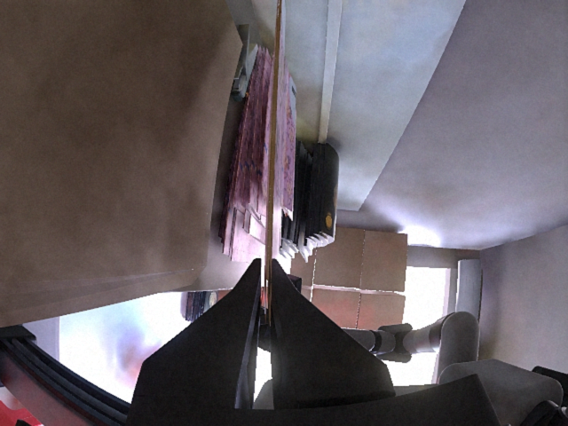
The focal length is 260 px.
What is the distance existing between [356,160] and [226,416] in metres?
1.234

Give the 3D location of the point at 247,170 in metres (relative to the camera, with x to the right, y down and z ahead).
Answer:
(-0.065, -0.074, 0.458)

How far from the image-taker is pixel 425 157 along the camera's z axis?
1.073 m

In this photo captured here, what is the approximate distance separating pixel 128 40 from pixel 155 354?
0.222 meters

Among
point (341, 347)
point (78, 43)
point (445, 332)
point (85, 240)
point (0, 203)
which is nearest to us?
point (341, 347)

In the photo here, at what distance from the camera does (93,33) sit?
11.7 centimetres

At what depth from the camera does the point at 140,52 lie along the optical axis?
0.564 feet

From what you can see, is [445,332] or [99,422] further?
[445,332]

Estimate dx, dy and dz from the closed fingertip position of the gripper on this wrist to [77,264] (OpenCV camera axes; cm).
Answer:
(-13.3, 1.0, 2.4)

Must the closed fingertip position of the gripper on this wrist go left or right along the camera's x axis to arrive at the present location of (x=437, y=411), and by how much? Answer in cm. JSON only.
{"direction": "right", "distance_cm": 3.6}

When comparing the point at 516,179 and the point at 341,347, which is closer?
the point at 341,347

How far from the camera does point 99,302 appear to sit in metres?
0.164

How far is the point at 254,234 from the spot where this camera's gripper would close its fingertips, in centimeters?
43.2

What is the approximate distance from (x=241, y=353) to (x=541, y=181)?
68.67 inches

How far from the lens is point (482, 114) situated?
0.691 metres

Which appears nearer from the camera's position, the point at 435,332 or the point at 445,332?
the point at 445,332

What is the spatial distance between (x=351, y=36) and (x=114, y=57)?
1.890 feet

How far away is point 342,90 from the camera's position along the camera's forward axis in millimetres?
741

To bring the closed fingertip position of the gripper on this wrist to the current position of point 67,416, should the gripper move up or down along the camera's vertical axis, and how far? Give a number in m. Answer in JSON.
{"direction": "down", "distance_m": 0.303}

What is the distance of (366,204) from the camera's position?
6.140 feet

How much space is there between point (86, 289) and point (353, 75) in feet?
2.510

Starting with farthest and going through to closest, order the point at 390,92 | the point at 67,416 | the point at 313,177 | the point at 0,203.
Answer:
1. the point at 313,177
2. the point at 390,92
3. the point at 67,416
4. the point at 0,203

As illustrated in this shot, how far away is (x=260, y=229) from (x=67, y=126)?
498mm

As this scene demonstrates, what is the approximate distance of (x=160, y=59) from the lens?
20.1cm

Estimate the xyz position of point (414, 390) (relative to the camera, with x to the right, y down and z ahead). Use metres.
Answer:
(0.186, 0.254, 0.285)

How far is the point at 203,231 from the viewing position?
0.353 metres

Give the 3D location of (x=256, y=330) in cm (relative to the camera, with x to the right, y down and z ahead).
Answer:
(-1.0, 4.5, 9.4)
